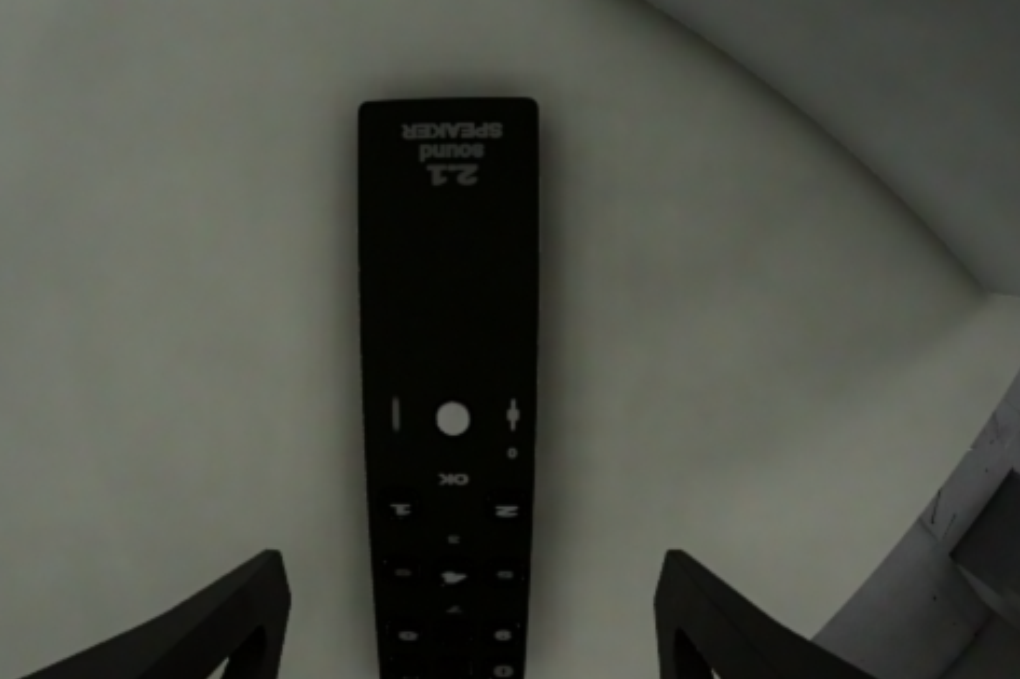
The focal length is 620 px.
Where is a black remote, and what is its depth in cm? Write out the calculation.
Location: (438, 574)
Edges: (362, 397), (536, 397)
Apparent span = 536 - 362 = 174 px
Physical span ≈ 3.9 cm
Distance from the camera = focal length × physical span / apparent span = 620 × 3.9 / 174 = 13.9 cm
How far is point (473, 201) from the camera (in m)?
0.127
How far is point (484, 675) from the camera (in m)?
0.155
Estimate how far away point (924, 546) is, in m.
0.497
